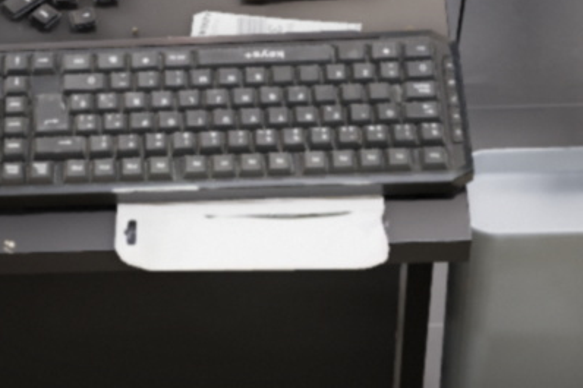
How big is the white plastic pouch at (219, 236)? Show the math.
Real size ≈ 17.9 cm
Opposite edges: (115, 240), (384, 231)
Apparent size = √((384 - 115)² + (240 - 231)²) = 269 px
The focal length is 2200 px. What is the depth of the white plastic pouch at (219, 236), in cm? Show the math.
Distance = focal length · real size / apparent size = 2200 · 17.9 / 269 = 146.4 cm
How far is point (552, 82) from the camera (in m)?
2.575
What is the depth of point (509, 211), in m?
1.916
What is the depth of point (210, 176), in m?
1.477
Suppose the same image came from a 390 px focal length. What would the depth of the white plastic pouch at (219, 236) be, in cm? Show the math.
Distance = focal length · real size / apparent size = 390 · 17.9 / 269 = 26.0 cm
